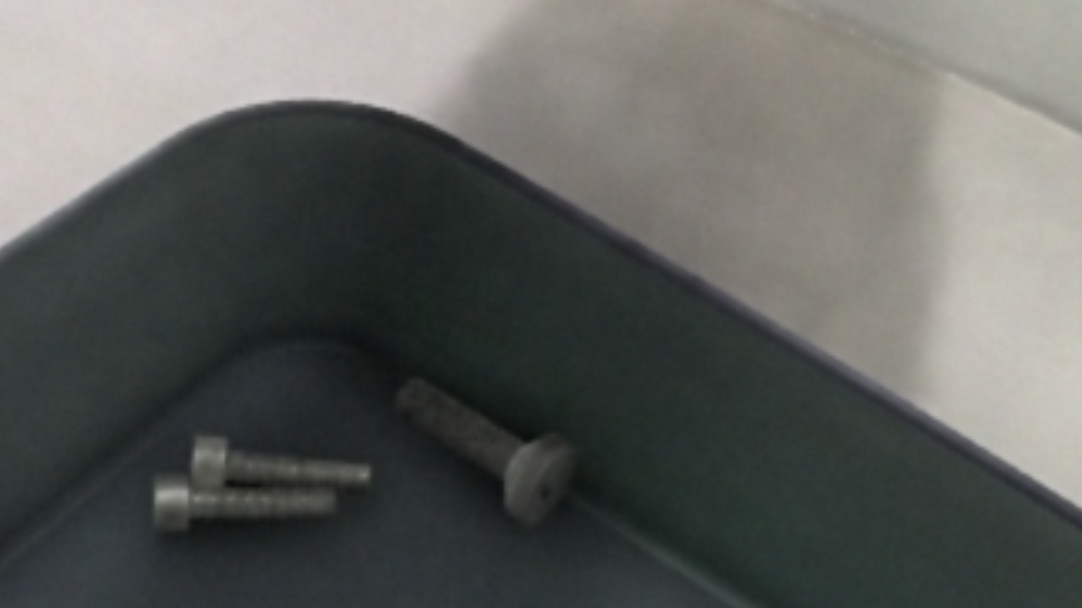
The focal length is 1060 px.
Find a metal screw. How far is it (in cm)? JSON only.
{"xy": [519, 468], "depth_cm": 13.7}
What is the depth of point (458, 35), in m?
0.23
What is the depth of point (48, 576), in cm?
12.9
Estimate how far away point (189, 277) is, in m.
0.14
